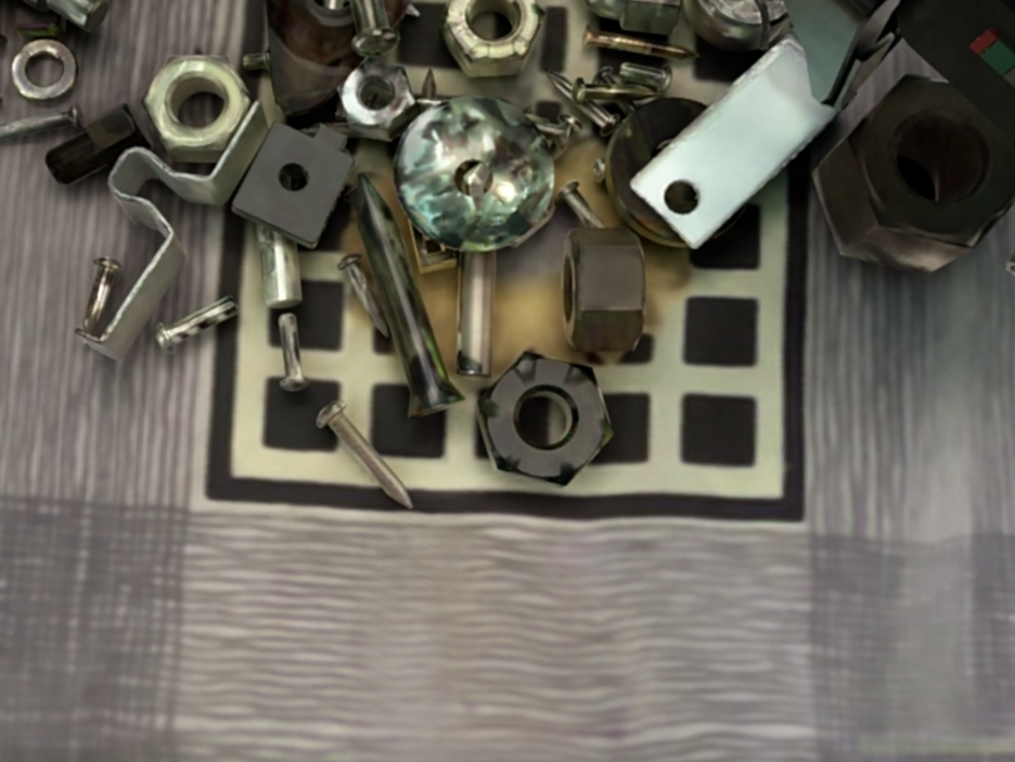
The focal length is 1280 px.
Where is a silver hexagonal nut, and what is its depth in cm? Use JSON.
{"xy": [382, 81], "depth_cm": 25.7}
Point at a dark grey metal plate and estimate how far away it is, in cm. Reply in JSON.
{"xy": [265, 185], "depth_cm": 24.9}
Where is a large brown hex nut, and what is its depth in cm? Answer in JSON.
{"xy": [961, 178], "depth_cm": 25.4}
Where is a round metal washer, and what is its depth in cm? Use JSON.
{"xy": [427, 195], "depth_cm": 25.1}
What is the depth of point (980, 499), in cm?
25.9
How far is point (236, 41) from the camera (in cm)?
26.7
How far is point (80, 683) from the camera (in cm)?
24.1
